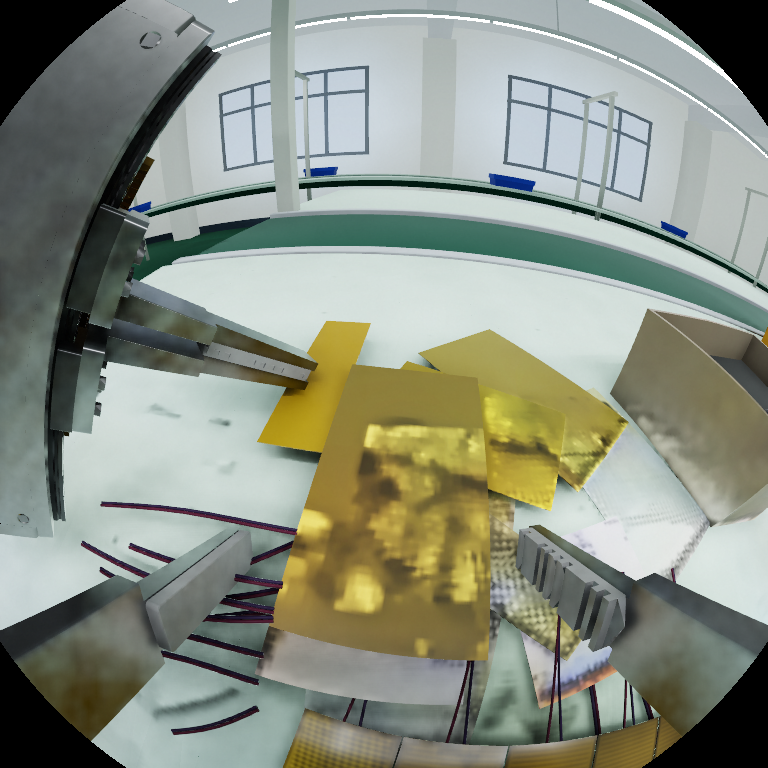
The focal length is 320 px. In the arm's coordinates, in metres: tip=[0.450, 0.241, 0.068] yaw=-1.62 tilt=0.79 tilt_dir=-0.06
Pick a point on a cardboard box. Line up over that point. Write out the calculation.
Cardboard box: pixel (672, 355)
Where the gripper would land: (386, 563)
Offset right in the image ~ 0.128 m
Offset up in the image ~ 0.054 m
Image right, in the arm's axes = (cos(yaw), sin(yaw)) = (cos(-1.62), sin(-1.62)) = (-0.049, -0.999)
Image up, in the arm's axes = (-sin(yaw), cos(yaw)) = (0.999, -0.049)
Move = offset right * image right + offset up * image up = 0.128 * (-0.049, -0.999) + 0.054 * (0.999, -0.049) = (0.048, -0.131) m
Goal = tip + move = (0.450, 0.241) + (0.048, -0.131) = (0.498, 0.110) m
Distance to move = sqrt(0.048**2 + (-0.131)**2) = 0.140 m
Lined up before moving (within 0.02 m)? 0.140 >= 0.02, so no
